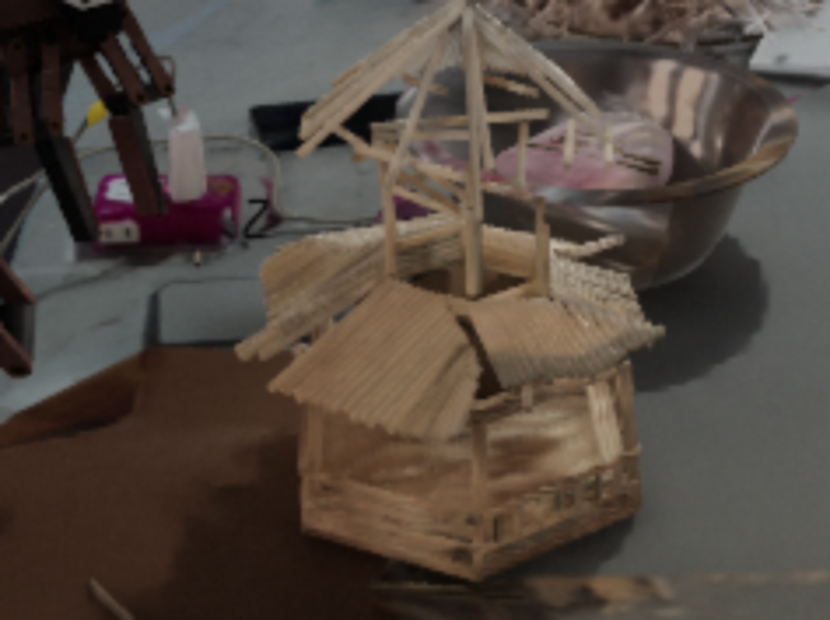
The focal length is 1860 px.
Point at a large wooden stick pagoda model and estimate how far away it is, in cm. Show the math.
Position in the image: (506, 464)
Edge pixels: (357, 63), (540, 552)
Size in the image = sqrt((540 - 357)^2 + (552 - 63)^2) = 522 px
Real size ≈ 27.3 cm
Distance = focal length * real size / size in the image = 1860 * 27.3 / 522 = 97.3 cm
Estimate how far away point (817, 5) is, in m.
1.721
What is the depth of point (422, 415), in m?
0.920
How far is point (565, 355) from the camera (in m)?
0.946
